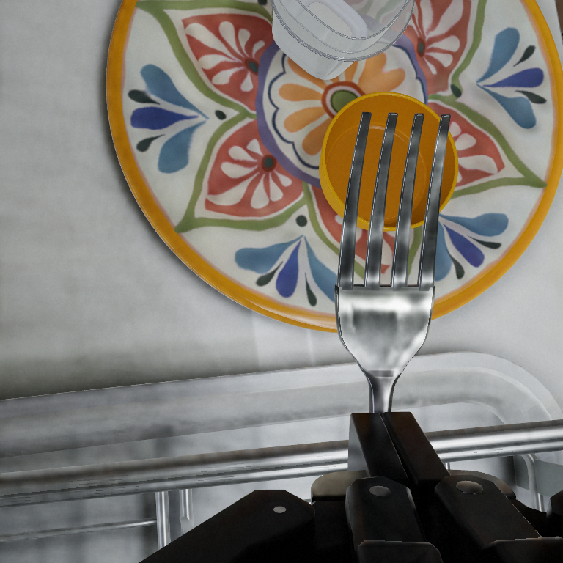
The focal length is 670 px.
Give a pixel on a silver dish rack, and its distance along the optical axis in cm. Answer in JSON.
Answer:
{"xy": [47, 489], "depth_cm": 21.2}

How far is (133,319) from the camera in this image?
0.350 meters

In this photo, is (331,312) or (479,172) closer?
(331,312)

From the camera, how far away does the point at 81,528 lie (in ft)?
1.009

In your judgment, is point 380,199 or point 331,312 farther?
point 331,312

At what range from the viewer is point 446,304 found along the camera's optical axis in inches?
14.33

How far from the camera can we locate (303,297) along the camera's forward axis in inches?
13.82

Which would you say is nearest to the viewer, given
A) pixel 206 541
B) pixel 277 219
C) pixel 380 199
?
pixel 206 541

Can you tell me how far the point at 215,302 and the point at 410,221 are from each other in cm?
21.8

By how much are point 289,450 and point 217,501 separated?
0.129 meters

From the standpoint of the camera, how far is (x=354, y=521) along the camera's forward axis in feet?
0.355

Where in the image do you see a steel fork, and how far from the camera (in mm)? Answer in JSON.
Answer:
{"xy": [394, 311], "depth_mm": 159}

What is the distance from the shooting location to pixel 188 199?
13.67 inches

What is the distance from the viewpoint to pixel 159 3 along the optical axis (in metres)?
0.355

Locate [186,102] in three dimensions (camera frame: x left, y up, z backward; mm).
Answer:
(51, 96, -357)

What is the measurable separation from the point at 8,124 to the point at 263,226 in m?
0.144

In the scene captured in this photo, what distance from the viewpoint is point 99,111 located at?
0.359 meters

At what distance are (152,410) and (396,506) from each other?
0.230 m

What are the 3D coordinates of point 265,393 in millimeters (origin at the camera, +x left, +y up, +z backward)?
(8, -56, -336)
